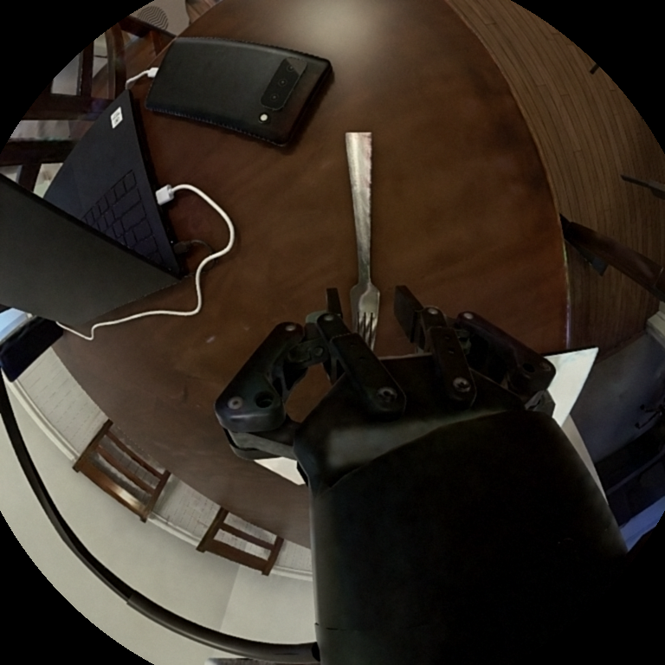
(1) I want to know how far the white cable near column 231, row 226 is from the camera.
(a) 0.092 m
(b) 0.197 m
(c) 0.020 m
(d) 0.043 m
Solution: (b) 0.197 m
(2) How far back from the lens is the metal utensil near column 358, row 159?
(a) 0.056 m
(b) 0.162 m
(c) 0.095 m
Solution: (b) 0.162 m
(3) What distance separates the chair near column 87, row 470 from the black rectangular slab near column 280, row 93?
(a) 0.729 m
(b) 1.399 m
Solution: (b) 1.399 m
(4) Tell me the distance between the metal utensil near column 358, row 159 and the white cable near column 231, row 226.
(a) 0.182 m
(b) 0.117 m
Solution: (b) 0.117 m
